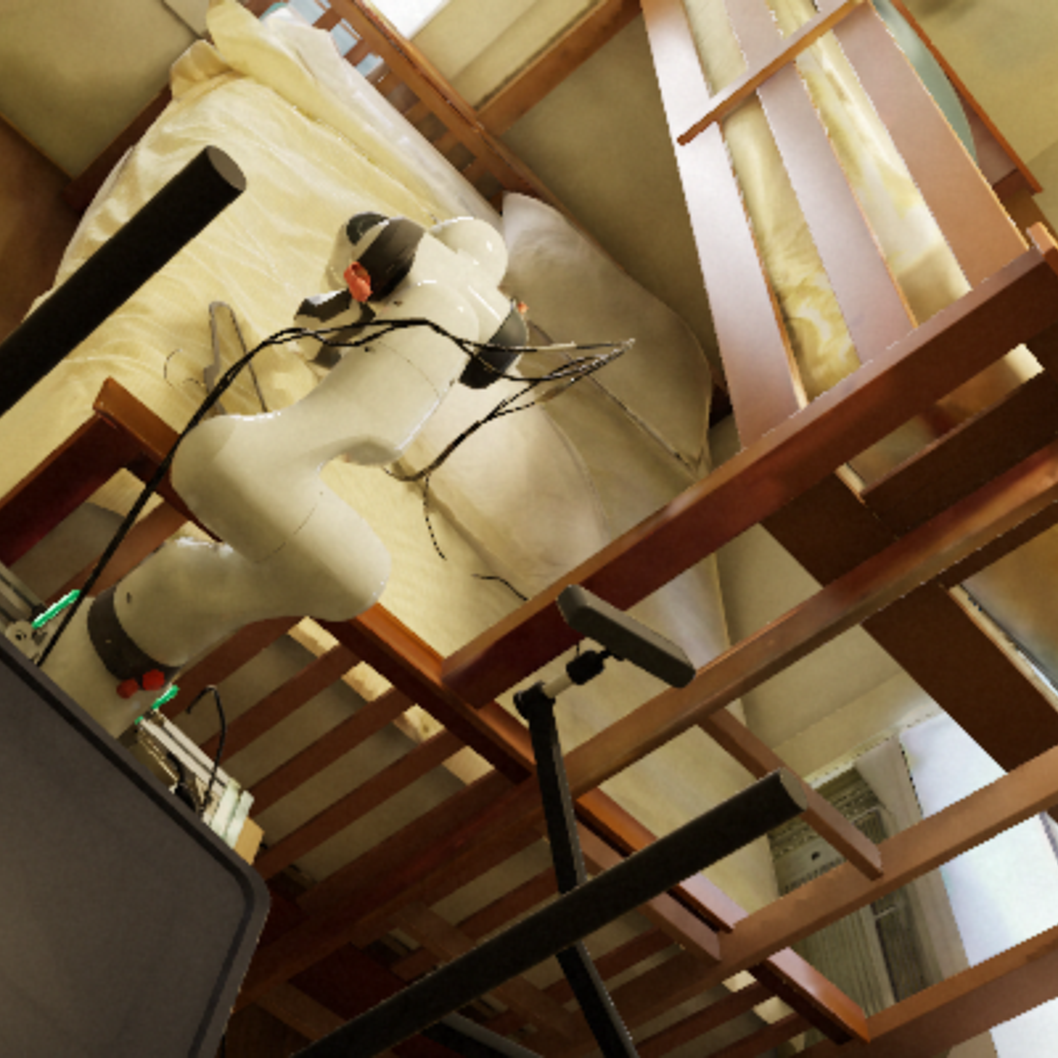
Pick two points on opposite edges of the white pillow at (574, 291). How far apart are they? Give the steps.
True size ≈ 66.5 cm
Edge pixels: (502, 226), (708, 413)
Apparent size = √((708 − 502)² + (413 − 226)²) = 278 px
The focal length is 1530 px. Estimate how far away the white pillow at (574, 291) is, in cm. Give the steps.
Depth = focal length × true size ÷ apparent size = 1530 × 66.5 ÷ 278 = 366.0 cm
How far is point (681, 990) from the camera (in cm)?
223.2
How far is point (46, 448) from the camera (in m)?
1.956
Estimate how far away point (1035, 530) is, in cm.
184.3
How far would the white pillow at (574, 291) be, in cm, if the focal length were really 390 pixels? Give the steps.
Depth = focal length × true size ÷ apparent size = 390 × 66.5 ÷ 278 = 93.3 cm
